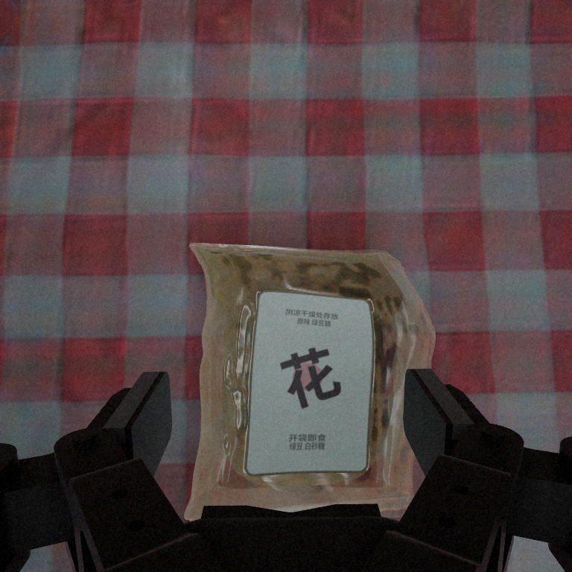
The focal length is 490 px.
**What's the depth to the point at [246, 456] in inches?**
7.3

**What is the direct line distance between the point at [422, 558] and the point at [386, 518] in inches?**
0.8

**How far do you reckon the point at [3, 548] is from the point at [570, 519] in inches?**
4.5

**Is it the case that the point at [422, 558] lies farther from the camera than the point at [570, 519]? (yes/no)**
No.

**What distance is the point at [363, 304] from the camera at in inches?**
7.6

